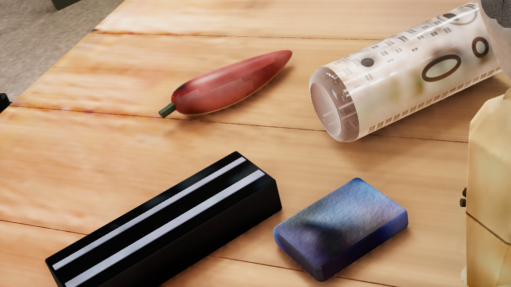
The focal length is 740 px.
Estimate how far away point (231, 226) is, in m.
0.53
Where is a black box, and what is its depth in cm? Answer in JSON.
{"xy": [146, 234], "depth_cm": 51.7}
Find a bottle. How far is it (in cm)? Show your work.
Position in the image: (363, 105)
Opposite edges: (388, 37), (419, 109)
Span in the image = sqrt((419 - 388)^2 + (109 - 37)^2) = 78 px
True span ≈ 6.3 cm
Depth = focal length * true span / span in the image = 740 * 6.3 / 78 = 59.8 cm
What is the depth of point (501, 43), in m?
0.25
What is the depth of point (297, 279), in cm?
49.5
